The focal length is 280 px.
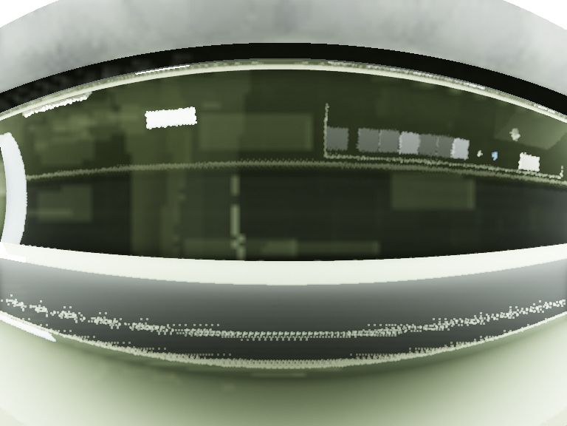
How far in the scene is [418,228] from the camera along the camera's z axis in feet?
0.249

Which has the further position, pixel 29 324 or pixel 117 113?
pixel 117 113

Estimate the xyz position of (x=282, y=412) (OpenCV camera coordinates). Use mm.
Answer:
(0, 33, 37)

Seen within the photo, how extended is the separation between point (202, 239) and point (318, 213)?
33 millimetres

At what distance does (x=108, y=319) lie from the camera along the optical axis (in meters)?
0.051

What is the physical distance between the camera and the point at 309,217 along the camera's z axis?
3.00 inches

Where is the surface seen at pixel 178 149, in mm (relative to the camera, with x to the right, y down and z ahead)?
(-31, -18, 75)

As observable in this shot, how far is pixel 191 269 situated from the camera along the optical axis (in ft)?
0.205

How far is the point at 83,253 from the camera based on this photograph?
7.0cm

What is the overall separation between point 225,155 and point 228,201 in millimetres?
13

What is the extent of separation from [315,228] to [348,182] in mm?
16

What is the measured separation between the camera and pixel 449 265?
0.206 ft

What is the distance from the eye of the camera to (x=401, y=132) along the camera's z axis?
7.3 centimetres

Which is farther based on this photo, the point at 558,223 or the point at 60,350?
the point at 558,223

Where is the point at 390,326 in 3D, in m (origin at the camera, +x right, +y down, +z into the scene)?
(0.023, 0.024, 0.052)

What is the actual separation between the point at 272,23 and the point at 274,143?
0.039m

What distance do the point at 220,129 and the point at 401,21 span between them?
55 mm

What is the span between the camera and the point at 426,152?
75mm

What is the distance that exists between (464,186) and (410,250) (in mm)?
30

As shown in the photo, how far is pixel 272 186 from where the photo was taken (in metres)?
0.077
